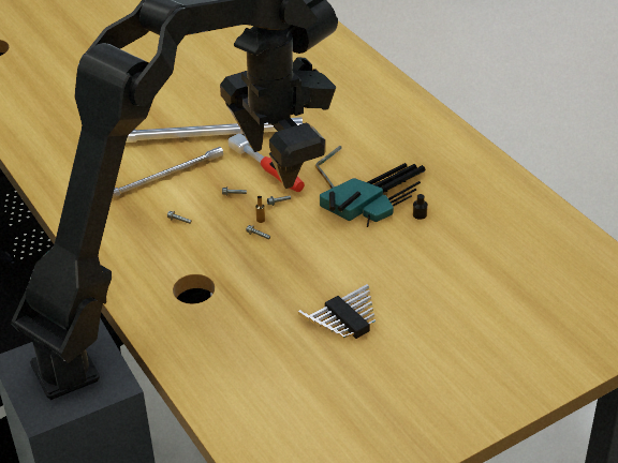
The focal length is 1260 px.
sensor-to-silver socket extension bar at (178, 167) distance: 1.7 m
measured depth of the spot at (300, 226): 1.7 m
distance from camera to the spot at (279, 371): 1.5 m
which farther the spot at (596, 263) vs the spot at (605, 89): The spot at (605, 89)
